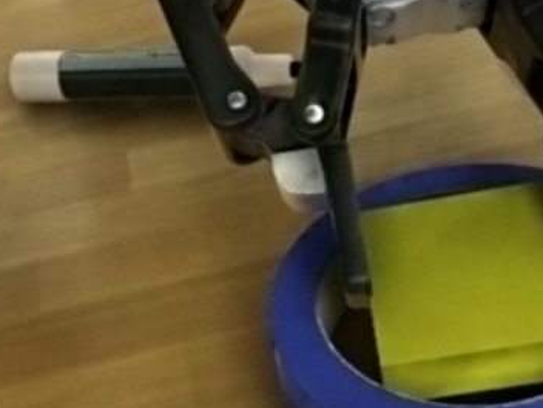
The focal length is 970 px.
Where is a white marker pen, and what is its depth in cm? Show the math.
Location: (54, 67)
Endpoints: (102, 51), (103, 98)
Apparent span = sqrt((103 - 102)^2 + (98 - 51)^2) = 47 px
True span: about 1.8 cm
Depth = focal length * true span / apparent span = 970 * 1.8 / 47 = 37.1 cm
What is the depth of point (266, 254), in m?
0.29
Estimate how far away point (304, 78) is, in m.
0.24
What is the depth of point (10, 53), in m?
0.42
